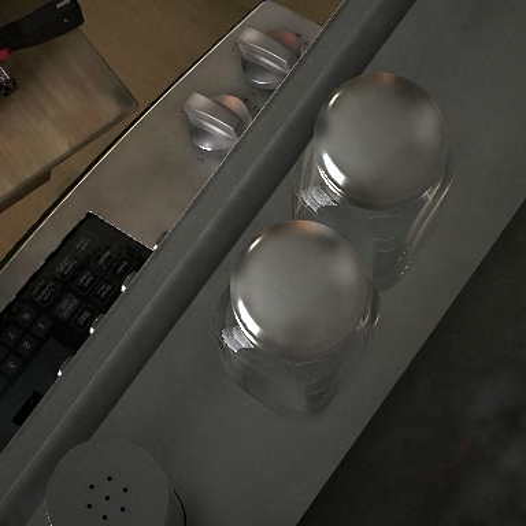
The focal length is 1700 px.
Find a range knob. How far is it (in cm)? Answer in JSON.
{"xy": [218, 133], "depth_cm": 135.3}
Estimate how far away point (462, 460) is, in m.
0.469
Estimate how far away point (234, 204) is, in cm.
50.8
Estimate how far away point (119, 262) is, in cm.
135.2
